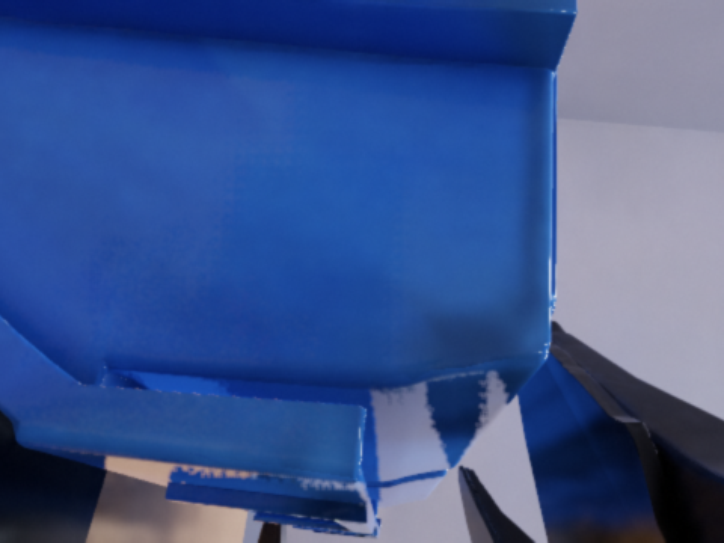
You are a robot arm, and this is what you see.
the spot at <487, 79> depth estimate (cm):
10
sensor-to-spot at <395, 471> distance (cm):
18
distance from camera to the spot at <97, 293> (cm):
9
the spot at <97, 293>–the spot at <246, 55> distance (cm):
4
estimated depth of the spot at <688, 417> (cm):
9
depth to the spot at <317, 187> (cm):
9
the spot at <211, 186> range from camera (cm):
9
